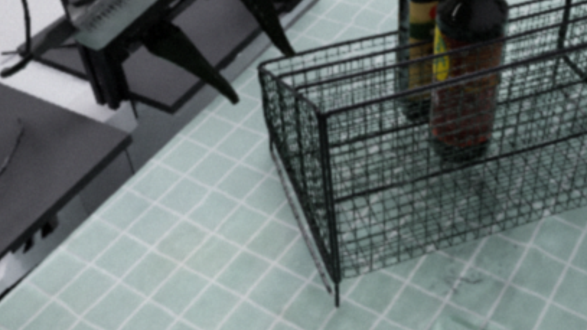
For this image, determine the depth of the point at x=485, y=58. Tell me briefly.
Close to 0.631 meters.
For this image, determine the depth of the black wire rack @ x=335, y=254. Tell me briefly.
Close to 0.606 meters.
For this image, determine the depth of the point at x=374, y=198. Tell me briefly.
Close to 0.757 meters.
For this image, determine the depth of the point at x=293, y=258. Tell me briefly.
Close to 0.710 meters.
For this image, determine the depth of the point at x=32, y=98. Tell me briefly.
Close to 0.891 meters.
For this image, determine the depth of the point at x=483, y=268. Tell me briefly.
Close to 0.681 meters.
Camera distance of the point at x=98, y=28? Tell me briefly.
Somewhere near 0.420 meters.
I need the actual distance from the black wire rack @ x=335, y=254 to the point at x=485, y=58, not the on-screen one. Tell me briefly.
Roughly 0.214 meters.
